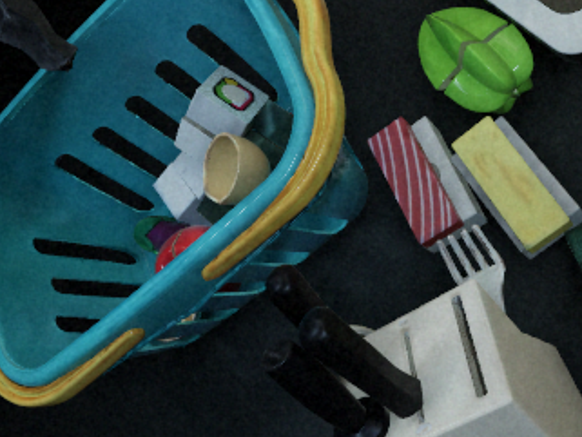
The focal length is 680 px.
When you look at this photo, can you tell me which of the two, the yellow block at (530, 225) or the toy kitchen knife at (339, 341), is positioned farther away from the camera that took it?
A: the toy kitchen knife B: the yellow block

B: the yellow block

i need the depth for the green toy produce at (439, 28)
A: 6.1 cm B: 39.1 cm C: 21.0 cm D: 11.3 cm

B: 39.1 cm

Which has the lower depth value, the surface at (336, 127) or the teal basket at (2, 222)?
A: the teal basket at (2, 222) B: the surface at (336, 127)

B: the surface at (336, 127)

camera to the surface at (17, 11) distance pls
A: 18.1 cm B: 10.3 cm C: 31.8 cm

A: 18.1 cm

